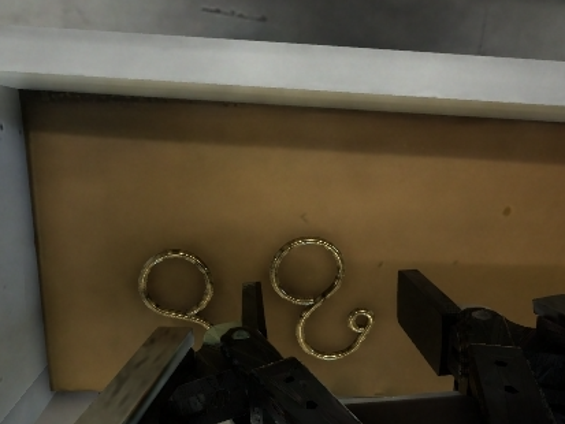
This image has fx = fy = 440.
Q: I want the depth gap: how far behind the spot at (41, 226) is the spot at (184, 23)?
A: About 45.1 cm.
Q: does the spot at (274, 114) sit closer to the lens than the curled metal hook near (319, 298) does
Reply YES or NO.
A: YES.
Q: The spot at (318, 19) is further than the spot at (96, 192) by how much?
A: 47.0 cm behind.
